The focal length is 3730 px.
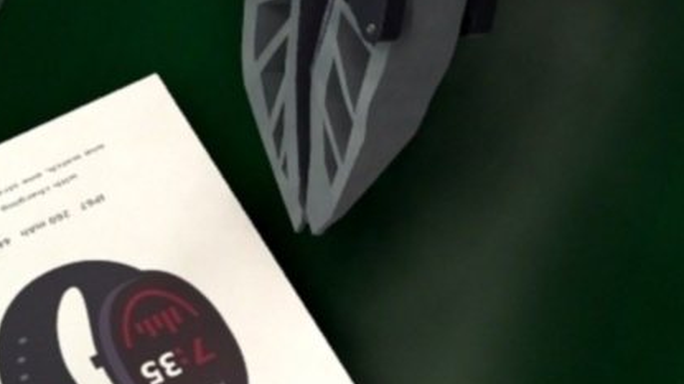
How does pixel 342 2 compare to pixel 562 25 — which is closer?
pixel 342 2

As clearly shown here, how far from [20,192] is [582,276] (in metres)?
0.151

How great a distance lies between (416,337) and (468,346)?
14 millimetres

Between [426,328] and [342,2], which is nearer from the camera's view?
[342,2]

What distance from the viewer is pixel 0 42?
103.9 centimetres

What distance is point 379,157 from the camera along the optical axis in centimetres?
93.8

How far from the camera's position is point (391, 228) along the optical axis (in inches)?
39.56

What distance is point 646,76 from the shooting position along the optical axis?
3.377 feet

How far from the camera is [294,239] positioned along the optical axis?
3.292ft

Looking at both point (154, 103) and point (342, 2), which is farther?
point (154, 103)

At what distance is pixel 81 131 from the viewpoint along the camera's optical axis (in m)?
0.995

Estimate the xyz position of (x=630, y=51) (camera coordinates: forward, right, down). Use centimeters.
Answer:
(103.4, 8.0, -3.9)

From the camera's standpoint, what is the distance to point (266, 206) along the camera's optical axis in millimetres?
1009

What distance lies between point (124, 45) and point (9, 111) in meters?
0.038

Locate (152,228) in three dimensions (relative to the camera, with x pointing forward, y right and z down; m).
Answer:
(0.979, -0.050, 0.010)

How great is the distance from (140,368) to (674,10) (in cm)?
19.3

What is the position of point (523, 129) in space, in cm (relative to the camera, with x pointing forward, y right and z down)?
(102.1, 5.0, -1.7)

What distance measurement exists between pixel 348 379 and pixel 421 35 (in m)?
0.095

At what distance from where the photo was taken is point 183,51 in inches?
40.80

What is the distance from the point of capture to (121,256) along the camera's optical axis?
0.974m

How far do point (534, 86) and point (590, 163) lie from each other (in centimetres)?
2.9
